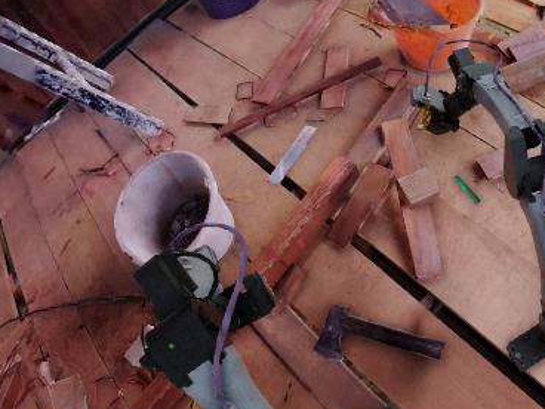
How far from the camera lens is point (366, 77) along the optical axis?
1.193m

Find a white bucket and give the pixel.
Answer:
(188, 180)

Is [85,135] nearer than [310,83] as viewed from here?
No

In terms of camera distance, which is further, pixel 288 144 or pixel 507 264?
pixel 288 144

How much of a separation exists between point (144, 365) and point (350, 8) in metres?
1.285

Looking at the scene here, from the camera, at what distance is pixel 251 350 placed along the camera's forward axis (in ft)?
3.085

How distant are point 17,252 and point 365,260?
3.986ft

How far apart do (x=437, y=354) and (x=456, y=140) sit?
21.09 inches

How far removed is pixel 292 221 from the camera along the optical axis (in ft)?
3.051

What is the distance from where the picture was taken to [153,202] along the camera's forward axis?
1.088 meters

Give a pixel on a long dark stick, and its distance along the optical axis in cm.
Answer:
[336,77], 119.8 cm

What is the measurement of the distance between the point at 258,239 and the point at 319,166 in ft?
0.805

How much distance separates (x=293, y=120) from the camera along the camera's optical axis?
1206mm

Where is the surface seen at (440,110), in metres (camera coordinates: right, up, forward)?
(0.384, 0.213, 0.910)

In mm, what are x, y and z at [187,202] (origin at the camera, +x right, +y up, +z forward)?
(-232, 5, 1153)

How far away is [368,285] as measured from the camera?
3.022ft

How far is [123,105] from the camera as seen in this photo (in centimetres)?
122.2

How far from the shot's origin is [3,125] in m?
1.653
